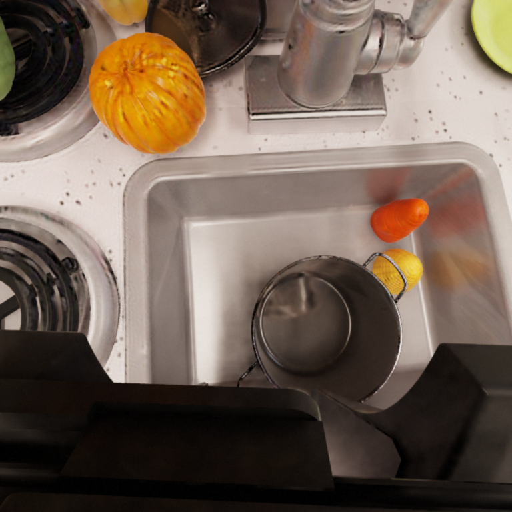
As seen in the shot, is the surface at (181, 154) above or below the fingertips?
above
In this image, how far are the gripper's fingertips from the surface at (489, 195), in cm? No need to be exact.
about 19 cm
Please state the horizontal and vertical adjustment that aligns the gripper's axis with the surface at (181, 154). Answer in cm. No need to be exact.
5 cm to the left and 11 cm up
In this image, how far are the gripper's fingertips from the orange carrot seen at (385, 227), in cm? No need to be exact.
about 16 cm
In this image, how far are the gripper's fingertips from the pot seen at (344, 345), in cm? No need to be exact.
about 11 cm
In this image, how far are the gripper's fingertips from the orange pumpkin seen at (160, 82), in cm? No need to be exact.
about 16 cm
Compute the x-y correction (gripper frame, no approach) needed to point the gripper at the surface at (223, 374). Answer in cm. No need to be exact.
3 cm to the left and 6 cm down
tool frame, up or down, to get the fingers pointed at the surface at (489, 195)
up
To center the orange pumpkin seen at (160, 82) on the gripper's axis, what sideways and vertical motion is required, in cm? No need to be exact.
5 cm to the left and 14 cm up
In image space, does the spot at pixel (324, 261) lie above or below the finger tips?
above
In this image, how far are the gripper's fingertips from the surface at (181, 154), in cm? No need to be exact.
about 15 cm
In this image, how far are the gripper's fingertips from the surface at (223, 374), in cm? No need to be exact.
about 9 cm
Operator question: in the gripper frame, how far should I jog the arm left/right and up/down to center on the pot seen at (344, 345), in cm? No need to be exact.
7 cm to the right and 4 cm down
